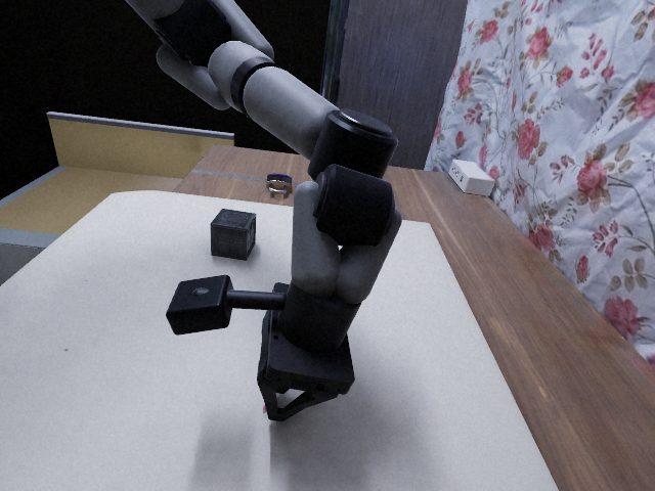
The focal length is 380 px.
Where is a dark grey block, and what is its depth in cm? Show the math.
Pixel: (237, 243)
Edges: (229, 257), (236, 210)
Apparent span = sqrt((236 - 229)**2 + (257 - 210)**2) = 48 px
Physical span ~ 7.3 cm
Depth = focal length * physical span / apparent span = 380 * 7.3 / 48 = 57.8 cm
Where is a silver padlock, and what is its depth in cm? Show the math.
Pixel: (273, 186)
Edges: (266, 182), (290, 185)
Apparent span = sqrt((290 - 266)**2 + (185 - 182)**2) = 24 px
Physical span ~ 5.2 cm
Depth = focal length * physical span / apparent span = 380 * 5.2 / 24 = 82.3 cm
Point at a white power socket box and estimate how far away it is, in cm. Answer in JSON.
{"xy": [464, 178], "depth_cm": 98.3}
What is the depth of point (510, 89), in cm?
91.9
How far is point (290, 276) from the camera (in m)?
0.550
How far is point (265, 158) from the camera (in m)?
1.018
